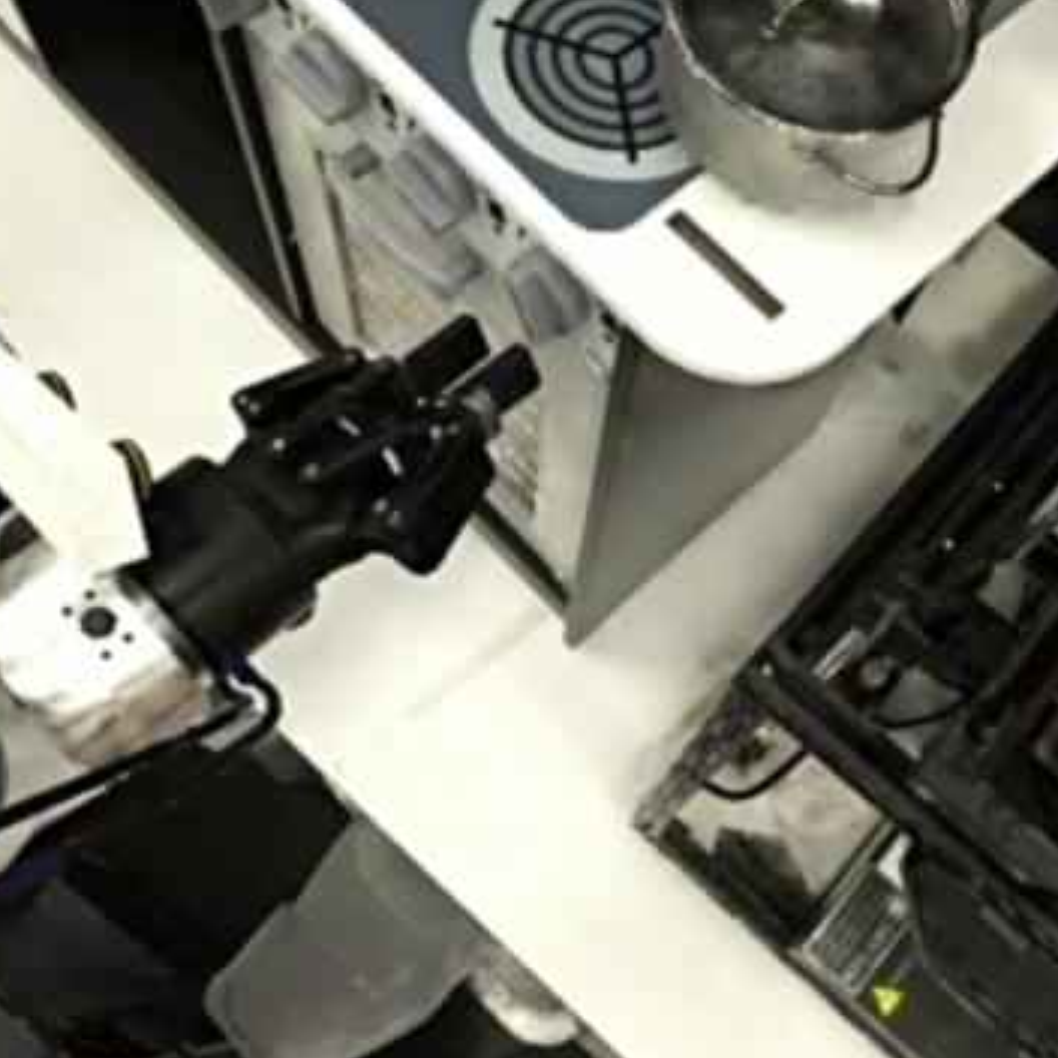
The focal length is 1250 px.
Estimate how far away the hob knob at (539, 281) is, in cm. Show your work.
Physical size ≈ 3.9 cm
Edge pixels: (523, 249), (565, 333)
Size in pixels = sqrt((565 - 523)^2 + (333 - 249)^2) = 94 px
Depth = focal length * physical size / size in pixels = 1250 * 3.9 / 94 = 51.9 cm
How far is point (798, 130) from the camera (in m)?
0.447
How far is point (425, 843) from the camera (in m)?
0.909
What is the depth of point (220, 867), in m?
1.708
